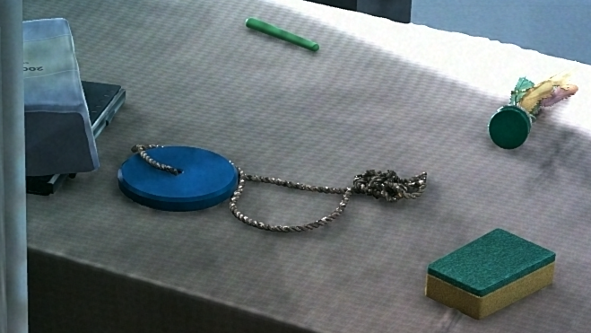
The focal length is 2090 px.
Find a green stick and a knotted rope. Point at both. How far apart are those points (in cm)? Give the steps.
Green stick: at (253, 22), depth ≈ 215.3 cm
Knotted rope: at (379, 185), depth ≈ 183.6 cm
Difference across the image ≈ 21.7 cm
Depth difference = 215.3 - 183.6 = 31.7 cm
Straight-line distance = √(difference across the image² + depth difference²) = √(21.7² + 31.7²) = 38.4 cm
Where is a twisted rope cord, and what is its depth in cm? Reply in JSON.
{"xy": [279, 182], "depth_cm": 185.5}
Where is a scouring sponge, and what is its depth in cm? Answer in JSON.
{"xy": [503, 274], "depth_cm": 168.2}
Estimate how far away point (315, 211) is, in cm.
182.0
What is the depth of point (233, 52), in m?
2.107
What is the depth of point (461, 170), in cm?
190.3
